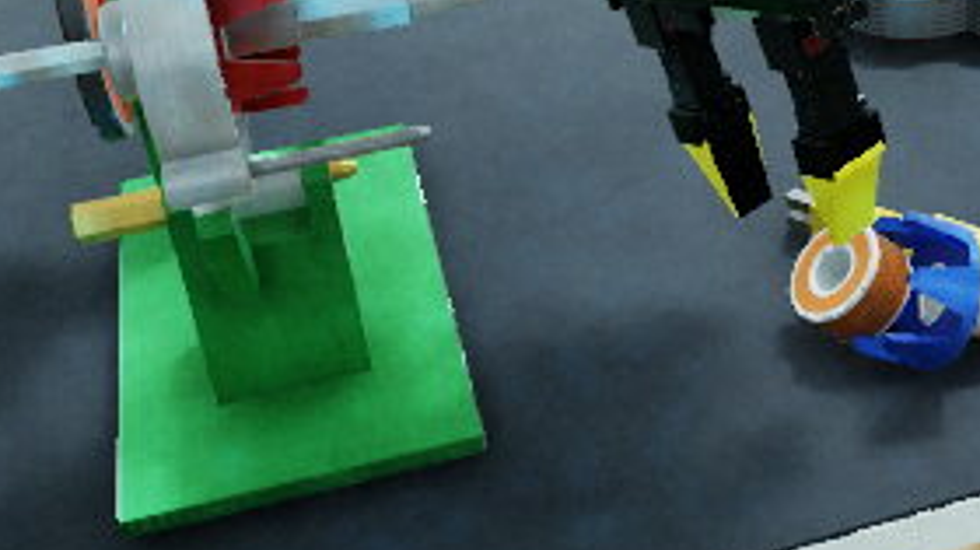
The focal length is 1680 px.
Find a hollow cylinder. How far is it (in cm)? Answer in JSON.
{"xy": [855, 296], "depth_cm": 64.0}
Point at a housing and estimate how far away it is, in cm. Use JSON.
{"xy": [201, 145], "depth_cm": 54.1}
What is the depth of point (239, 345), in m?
0.64
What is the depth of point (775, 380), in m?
0.66
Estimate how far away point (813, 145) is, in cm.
59.0
